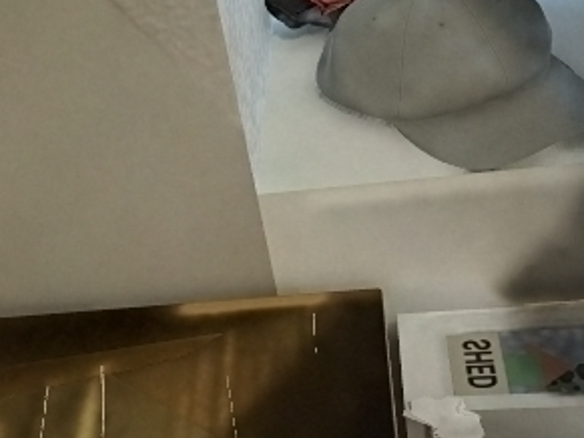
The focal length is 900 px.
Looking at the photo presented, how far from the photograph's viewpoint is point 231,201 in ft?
2.591

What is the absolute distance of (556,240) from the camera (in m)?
0.808

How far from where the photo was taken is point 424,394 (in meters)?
0.789

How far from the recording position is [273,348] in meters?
0.788

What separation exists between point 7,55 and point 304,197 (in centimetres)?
27.7

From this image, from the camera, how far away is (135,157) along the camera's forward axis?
76.1 centimetres

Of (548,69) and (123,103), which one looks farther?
(548,69)

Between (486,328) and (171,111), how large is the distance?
1.135ft

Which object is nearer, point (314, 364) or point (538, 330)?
point (314, 364)

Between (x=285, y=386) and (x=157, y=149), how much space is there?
0.742 ft

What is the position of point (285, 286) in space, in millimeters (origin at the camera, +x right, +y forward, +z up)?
(-6, 853, -63)

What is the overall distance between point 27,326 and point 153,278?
5.28 inches

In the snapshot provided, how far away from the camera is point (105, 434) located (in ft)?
2.413

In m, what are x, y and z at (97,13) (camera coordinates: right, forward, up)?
(-0.148, 0.675, 0.158)

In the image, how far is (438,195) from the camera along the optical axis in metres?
0.780

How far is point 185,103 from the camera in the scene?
2.380 ft
